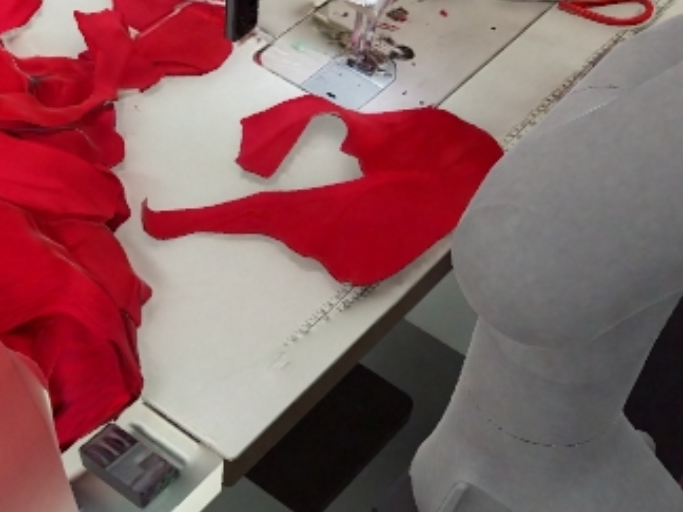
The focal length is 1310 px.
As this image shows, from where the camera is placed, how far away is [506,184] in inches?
27.18

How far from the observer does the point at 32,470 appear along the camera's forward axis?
0.770 metres

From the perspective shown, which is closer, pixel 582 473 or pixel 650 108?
pixel 650 108

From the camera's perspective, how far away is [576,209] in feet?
2.182

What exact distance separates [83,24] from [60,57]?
4.1 cm

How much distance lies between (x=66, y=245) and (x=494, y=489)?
41.2 centimetres

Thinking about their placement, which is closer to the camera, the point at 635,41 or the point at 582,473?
the point at 635,41

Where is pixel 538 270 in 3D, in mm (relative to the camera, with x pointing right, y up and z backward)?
(98, -8, -668)

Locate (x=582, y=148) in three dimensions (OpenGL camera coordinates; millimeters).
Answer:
(121, 53, -678)

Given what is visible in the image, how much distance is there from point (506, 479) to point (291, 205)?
1.289 feet

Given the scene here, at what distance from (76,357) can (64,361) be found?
0.010 meters

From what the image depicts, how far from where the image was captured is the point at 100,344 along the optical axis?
1.000 metres

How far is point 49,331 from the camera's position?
0.990 m

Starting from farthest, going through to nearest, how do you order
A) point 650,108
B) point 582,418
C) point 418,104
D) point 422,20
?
point 422,20 → point 418,104 → point 582,418 → point 650,108

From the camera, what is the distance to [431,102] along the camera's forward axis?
4.344 feet

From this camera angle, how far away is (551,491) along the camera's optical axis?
88.8 cm

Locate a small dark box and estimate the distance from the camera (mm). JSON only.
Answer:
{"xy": [119, 466], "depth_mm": 962}

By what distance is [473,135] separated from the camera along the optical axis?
1.278 meters
